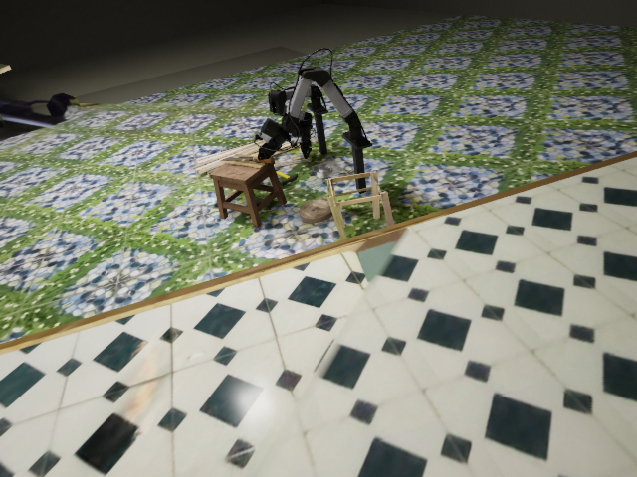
1. Give the depth of the brown stool located at <237, 181> relative to the camera.
Approx. 2.06 metres
2. In terms of distance to the camera, which is greater: pixel <300, 84> or pixel <217, 157>?
Pixel <217, 157>
3. Determine whether the round chopping block located at <315, 215> is positioned at a distance of less than 5 metres from the camera. Write 1 for yes and 0 for no.
1
4. Which is the more distant of pixel <286, 138> and pixel <329, 164>?
Pixel <329, 164>
